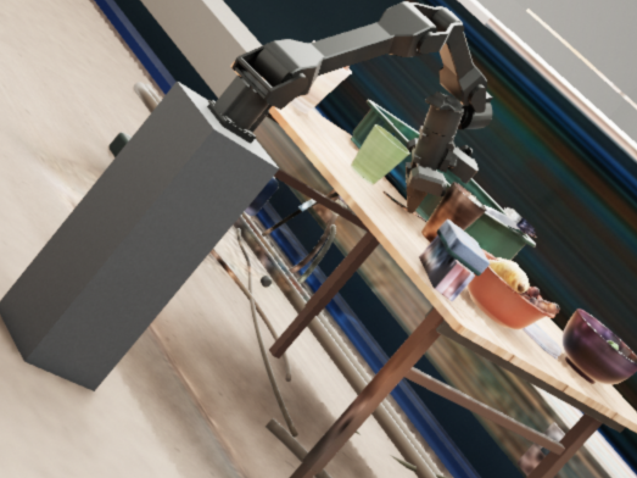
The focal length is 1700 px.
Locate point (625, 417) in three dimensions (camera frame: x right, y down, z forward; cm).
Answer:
(50.6, 29.4, 278.9)

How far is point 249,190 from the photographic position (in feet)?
8.144

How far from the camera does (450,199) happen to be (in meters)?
2.841

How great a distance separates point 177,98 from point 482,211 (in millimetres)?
628

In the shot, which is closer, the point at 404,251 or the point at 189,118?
the point at 189,118

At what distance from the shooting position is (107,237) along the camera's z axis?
8.061ft

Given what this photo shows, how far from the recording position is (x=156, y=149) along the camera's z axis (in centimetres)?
246.0

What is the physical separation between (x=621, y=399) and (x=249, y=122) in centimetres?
88.7

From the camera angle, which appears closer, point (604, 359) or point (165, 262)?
point (165, 262)

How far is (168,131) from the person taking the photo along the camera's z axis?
8.064 ft

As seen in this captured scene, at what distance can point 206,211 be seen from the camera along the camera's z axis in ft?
8.099

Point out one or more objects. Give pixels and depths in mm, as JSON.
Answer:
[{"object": "dark purple bowl", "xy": [615, 363], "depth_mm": 2773}, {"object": "striped rectangular block", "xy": [439, 273], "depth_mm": 2555}, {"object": "green cup", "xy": [376, 154], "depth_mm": 2894}, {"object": "orange bowl", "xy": [482, 287], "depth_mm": 2647}]

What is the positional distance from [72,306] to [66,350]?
0.080 metres

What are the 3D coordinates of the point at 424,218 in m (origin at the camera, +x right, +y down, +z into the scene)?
(0.188, -0.036, 3.014)

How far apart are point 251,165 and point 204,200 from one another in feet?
0.281

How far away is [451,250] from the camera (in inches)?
100.16

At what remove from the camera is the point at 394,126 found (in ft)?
10.243

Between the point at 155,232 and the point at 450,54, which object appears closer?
the point at 155,232
